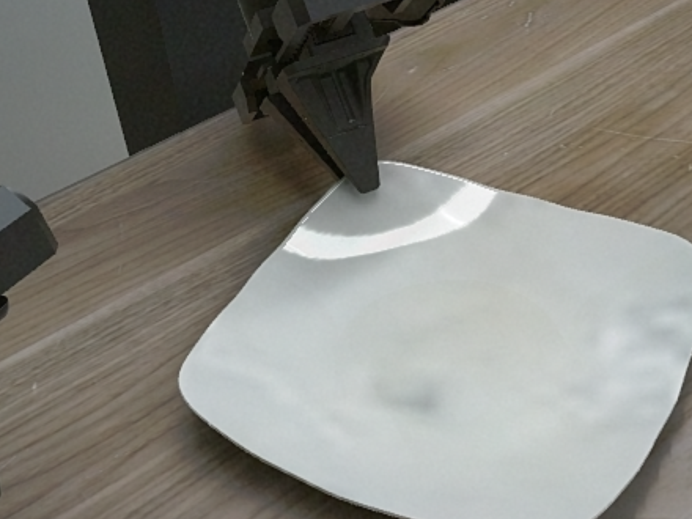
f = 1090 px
The white plate seen at column 386, row 368 appears at a camera distance of 0.51 m.
Pixel column 659, row 283 lies at a distance from the white plate seen at column 386, row 368 of about 0.14 m.
The nearer to the camera, of pixel column 258, row 331 and pixel column 691, row 167, is pixel column 258, row 331.
The estimated depth of pixel column 659, row 283 from the camera is 0.52 m.
Pixel column 598, row 230 lies at roughly 0.55 m from the camera.
In camera coordinates, pixel column 444, row 131 has a depth of 0.66 m.
